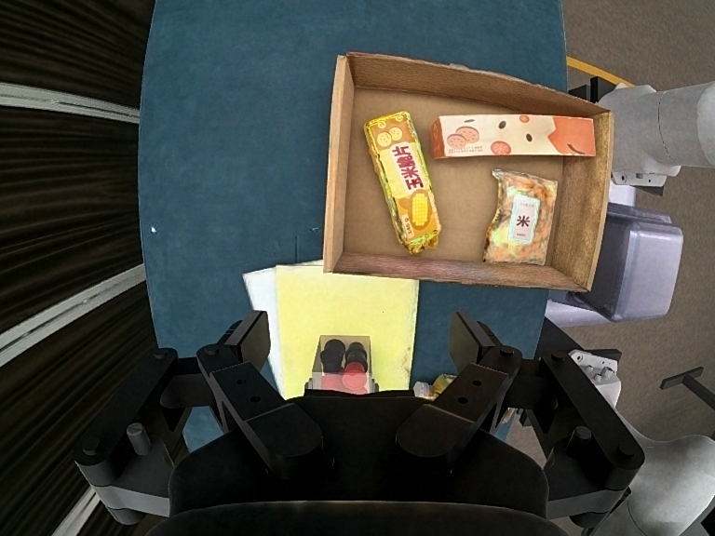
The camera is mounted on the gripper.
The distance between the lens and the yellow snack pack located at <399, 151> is 39 centimetres.
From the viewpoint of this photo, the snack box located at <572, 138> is 34 centimetres away.
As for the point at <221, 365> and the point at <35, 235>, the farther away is the point at <35, 235>.
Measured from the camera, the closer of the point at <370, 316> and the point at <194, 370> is the point at <194, 370>.
